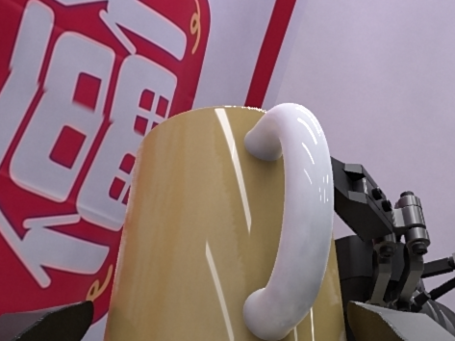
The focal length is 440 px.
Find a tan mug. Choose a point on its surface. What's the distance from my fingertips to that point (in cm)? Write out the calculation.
Where the fingertips would meet: at (221, 304), depth ≈ 15.7 cm
Tan mug: at (196, 336), depth ≈ 11.8 cm
Ahead = object depth - fingertip depth = 11.8 - 15.7 = -3.9 cm
Right of the fingertips ≈ -0.5 cm
Down from the fingertips ≈ -0.4 cm
Total distance = sqrt(ahead^2 + right^2 + down^2) = sqrt((-3.9)^2 + (-0.5)^2 + (-0.4)^2) = 4.0 cm
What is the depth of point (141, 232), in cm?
14.7
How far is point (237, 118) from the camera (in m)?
0.16
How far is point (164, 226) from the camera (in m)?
0.14
